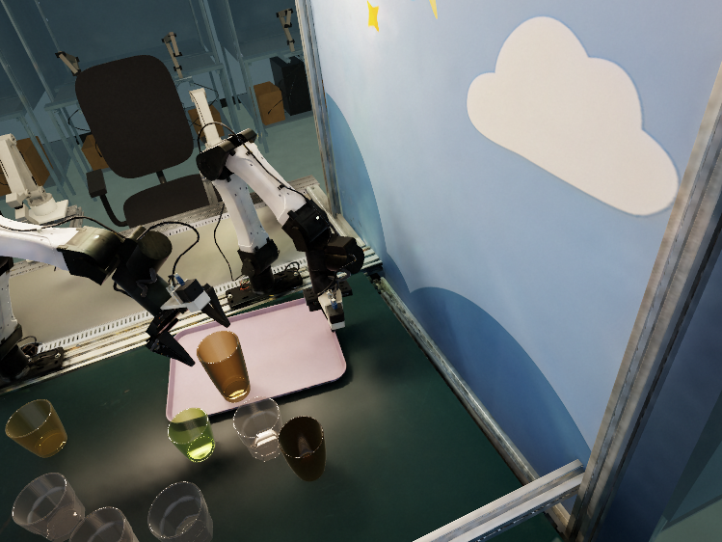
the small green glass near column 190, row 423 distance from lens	34.1 inches.
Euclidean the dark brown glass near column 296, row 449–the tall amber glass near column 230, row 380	7.2 inches.
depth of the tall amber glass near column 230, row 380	34.8 inches.
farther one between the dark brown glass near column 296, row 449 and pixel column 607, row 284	The dark brown glass near column 296, row 449.
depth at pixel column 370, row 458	32.7 inches.
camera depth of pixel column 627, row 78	16.4 inches.
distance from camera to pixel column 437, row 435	33.6 inches.
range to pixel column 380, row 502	30.3 inches.
